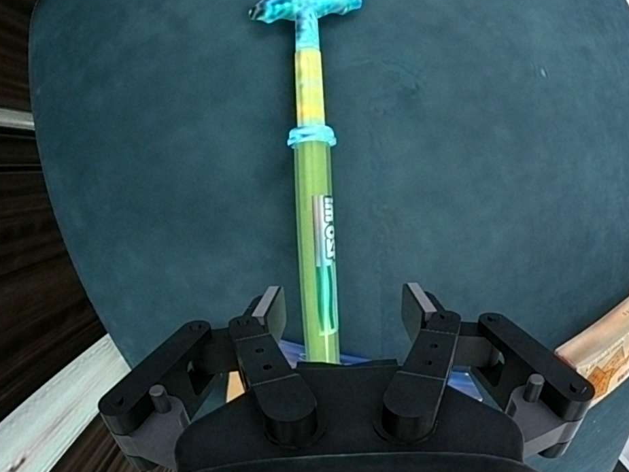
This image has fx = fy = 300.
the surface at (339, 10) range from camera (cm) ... 17.1
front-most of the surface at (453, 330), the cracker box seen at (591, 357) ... surface at (453, 330)
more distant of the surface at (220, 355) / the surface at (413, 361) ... surface at (220, 355)
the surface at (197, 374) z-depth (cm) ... 10.7
